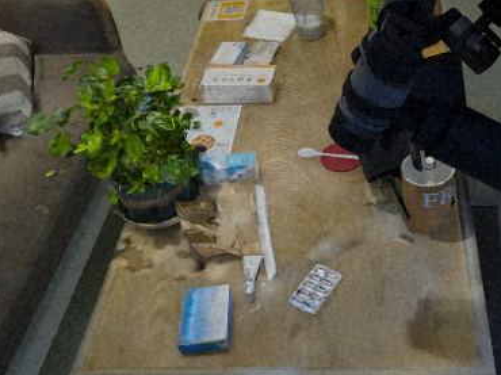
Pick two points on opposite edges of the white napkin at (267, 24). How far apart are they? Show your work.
Actual size ~ 11.4 cm
Opposite edges: (250, 22), (292, 28)
Size in the image = sqrt((292 - 250)**2 + (28 - 22)**2) = 42 px
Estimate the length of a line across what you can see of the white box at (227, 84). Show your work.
Actual size ~ 17.6 cm
Opposite edges: (197, 84), (278, 84)
Size in the image = 278 - 197 = 81 px
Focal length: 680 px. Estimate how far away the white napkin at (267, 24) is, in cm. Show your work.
Distance = focal length * actual size / size in the image = 680 * 11.4 / 42 = 184.6 cm
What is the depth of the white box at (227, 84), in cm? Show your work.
Distance = focal length * actual size / size in the image = 680 * 17.6 / 81 = 147.8 cm
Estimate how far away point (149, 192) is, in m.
1.198
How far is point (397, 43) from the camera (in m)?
0.775
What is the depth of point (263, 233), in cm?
121.2
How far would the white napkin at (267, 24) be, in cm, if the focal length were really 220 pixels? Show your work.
Distance = focal length * actual size / size in the image = 220 * 11.4 / 42 = 59.7 cm
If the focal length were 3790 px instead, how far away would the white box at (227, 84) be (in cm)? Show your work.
Distance = focal length * actual size / size in the image = 3790 * 17.6 / 81 = 823.5 cm
